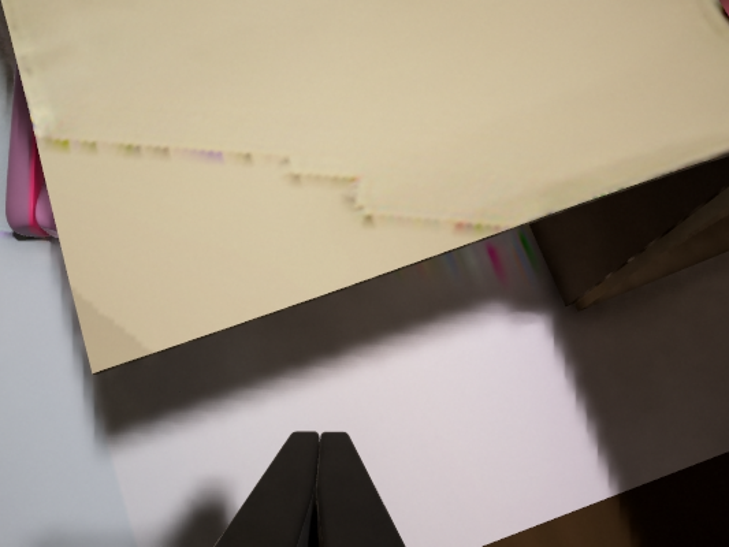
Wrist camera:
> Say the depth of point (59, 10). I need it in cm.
15.7
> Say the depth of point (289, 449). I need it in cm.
11.7
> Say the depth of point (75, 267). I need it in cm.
14.6
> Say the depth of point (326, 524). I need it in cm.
10.2
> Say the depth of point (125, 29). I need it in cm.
15.6
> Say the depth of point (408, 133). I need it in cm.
15.1
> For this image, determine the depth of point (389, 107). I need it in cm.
15.2
